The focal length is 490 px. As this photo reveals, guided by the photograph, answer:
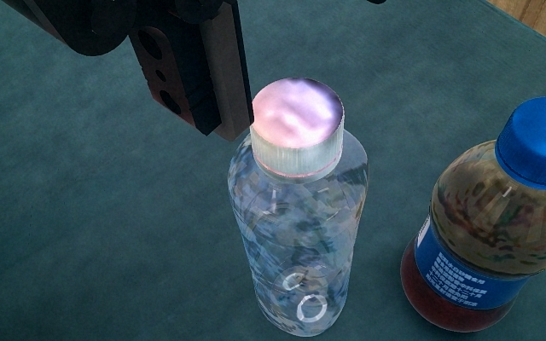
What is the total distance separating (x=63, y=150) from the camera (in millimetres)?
382

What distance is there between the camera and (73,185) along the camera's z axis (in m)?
0.362

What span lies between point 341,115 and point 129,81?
0.308m

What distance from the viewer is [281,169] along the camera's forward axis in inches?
6.33

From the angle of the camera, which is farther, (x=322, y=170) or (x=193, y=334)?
(x=193, y=334)

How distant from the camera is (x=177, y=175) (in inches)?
14.25

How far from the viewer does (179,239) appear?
13.06 inches

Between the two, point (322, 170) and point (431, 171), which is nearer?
point (322, 170)

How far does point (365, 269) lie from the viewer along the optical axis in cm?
31.2

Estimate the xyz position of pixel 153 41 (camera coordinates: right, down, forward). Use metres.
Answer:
(-0.023, -0.025, 0.094)

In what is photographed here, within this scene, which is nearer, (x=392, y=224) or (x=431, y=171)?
(x=392, y=224)

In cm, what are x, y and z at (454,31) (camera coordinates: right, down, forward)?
(16.1, -12.3, 43.0)

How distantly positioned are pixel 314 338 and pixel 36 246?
0.200m

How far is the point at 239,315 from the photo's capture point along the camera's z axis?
0.300m

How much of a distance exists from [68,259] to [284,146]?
23.7 cm

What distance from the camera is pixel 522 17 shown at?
110.2 cm

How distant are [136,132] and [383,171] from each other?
7.69 inches
